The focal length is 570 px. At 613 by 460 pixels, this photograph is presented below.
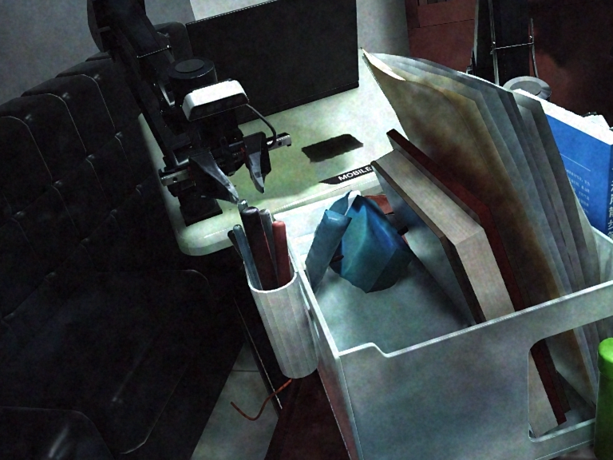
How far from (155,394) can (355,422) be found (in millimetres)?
972

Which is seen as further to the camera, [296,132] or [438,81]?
[296,132]

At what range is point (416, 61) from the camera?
453 millimetres

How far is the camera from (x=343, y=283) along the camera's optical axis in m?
0.550

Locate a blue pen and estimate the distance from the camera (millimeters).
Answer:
(239,239), 478 millimeters

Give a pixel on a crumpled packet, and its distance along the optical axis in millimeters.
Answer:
[368,271], 529 millimeters

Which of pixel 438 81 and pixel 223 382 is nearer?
pixel 438 81

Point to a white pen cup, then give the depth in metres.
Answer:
[284,323], 0.483 metres

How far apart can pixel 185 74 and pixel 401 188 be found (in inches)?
14.65

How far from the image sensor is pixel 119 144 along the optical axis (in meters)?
1.828

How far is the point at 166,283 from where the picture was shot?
1.505 metres

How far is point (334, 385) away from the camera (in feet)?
1.472

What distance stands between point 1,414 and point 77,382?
15.1 centimetres

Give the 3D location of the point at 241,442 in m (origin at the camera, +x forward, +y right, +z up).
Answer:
(1.555, -0.177, -0.576)

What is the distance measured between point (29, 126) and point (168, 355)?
2.308 feet

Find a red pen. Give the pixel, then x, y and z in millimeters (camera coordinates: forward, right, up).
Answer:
(282,255), at (490, -21, -22)

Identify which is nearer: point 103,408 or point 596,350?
point 596,350

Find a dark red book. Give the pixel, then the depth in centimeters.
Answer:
(462, 199), 40.4 centimeters

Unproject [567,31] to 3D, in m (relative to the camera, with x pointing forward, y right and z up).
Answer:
(2.191, 0.998, 0.759)

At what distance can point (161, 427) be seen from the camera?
4.564 ft

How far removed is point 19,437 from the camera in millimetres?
1073

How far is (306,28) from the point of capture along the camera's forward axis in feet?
4.136
